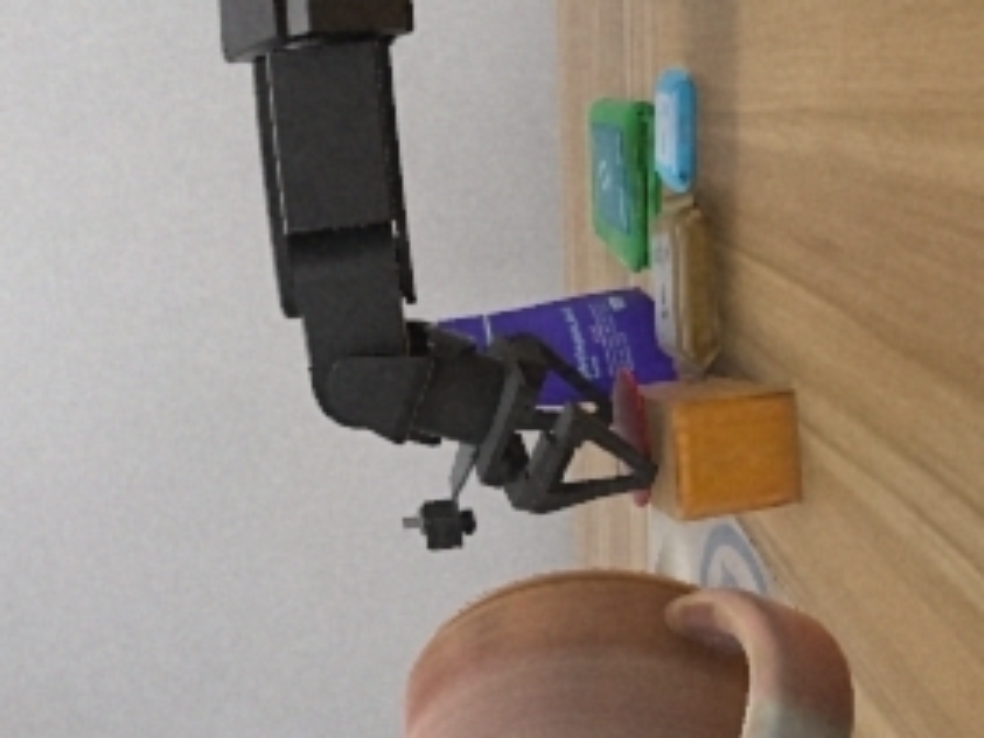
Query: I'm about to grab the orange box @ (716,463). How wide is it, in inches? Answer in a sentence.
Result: A grasp on the orange box @ (716,463) requires a jaw opening of about 3.4 inches.
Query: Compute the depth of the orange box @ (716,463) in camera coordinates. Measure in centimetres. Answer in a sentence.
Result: The camera sees the orange box @ (716,463) at a depth of 47.9 centimetres.
